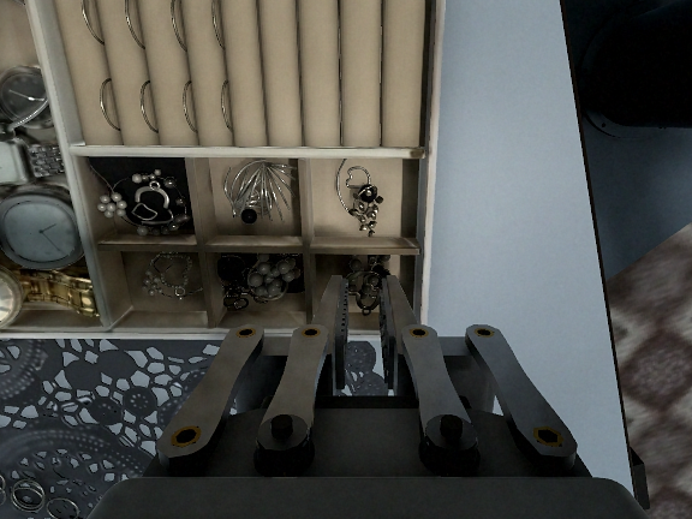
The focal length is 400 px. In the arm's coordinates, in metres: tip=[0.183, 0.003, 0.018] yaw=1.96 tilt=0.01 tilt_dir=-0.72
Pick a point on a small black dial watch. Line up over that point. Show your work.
Small black dial watch: pixel (22, 83)
Going straight down, the gripper lands at: (364, 291)
Offset right in the picture ≈ -0.142 m
Offset up in the picture ≈ 0.093 m
Picture right, in the arm's axes = (cos(yaw), sin(yaw)) = (cos(1.96), sin(1.96)) = (-0.379, 0.925)
Picture up, in the arm's axes = (-sin(yaw), cos(yaw)) = (-0.925, -0.379)
Move = offset right × picture right + offset up × picture up = -0.142 × (-0.379, 0.925) + 0.093 × (-0.925, -0.379) = (-0.032, -0.167) m
Goal = tip + move = (0.183, 0.003) + (-0.032, -0.167) = (0.151, -0.164) m
Distance to move = √((-0.032)² + (-0.167)²) = 0.170 m
Lined up before moving (within 0.02 m)? 0.170 ≥ 0.02, so no
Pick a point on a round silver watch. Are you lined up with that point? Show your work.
Round silver watch: pixel (28, 242)
Going straight down, the gripper lands at: (364, 291)
Offset right in the picture ≈ -0.152 m
Offset up in the picture ≈ 0.027 m
Picture right, in the arm's axes = (cos(yaw), sin(yaw)) = (cos(1.96), sin(1.96)) = (-0.379, 0.925)
Picture up, in the arm's axes = (-sin(yaw), cos(yaw)) = (-0.925, -0.379)
Move = offset right × picture right + offset up × picture up = -0.152 × (-0.379, 0.925) + 0.027 × (-0.925, -0.379) = (0.033, -0.151) m
Goal = tip + move = (0.183, 0.003) + (0.033, -0.151) = (0.216, -0.148) m
Distance to move = √(0.033² + (-0.151)²) = 0.155 m
Lined up (within 0.02 m)? 0.155 ≥ 0.02, so no
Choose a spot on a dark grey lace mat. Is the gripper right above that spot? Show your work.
Dark grey lace mat: pixel (24, 392)
Going straight down, the gripper lands at: (364, 291)
Offset right in the picture ≈ -0.198 m
Offset up in the picture ≈ -0.071 m
Picture right, in the arm's axes = (cos(yaw), sin(yaw)) = (cos(1.96), sin(1.96)) = (-0.379, 0.925)
Picture up, in the arm's axes = (-sin(yaw), cos(yaw)) = (-0.925, -0.379)
Move = offset right × picture right + offset up × picture up = -0.198 × (-0.379, 0.925) + (-0.071) × (-0.925, -0.379) = (0.141, -0.156) m
Goal = tip + move = (0.183, 0.003) + (0.141, -0.156) = (0.324, -0.153) m
Distance to move = √(0.141² + (-0.156)²) = 0.210 m
Lined up (within 0.02 m)? 0.210 ≥ 0.02, so no
